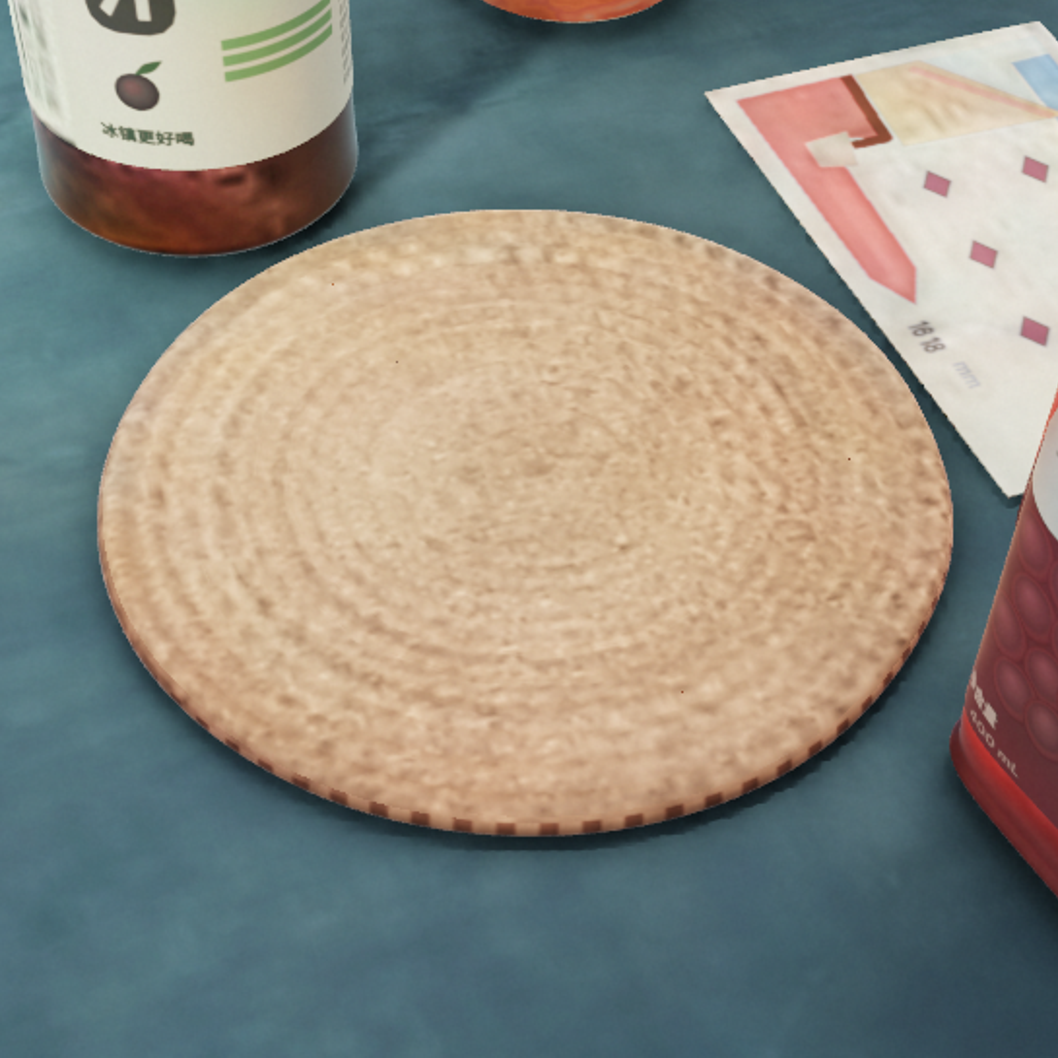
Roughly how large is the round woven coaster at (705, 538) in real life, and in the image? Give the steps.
True size ≈ 15.4 cm
Edges: (97, 523), (953, 523)
Size in pixels = 953 - 97 = 856 px
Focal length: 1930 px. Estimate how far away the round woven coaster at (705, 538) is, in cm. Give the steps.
Depth = focal length · true size / size in pixels = 1930 · 15.4 / 856 = 34.7 cm
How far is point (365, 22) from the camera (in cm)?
46.5
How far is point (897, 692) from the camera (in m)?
0.337
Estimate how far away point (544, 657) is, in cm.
32.7
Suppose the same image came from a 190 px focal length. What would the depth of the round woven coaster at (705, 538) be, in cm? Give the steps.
Depth = focal length · true size / size in pixels = 190 · 15.4 / 856 = 3.4 cm
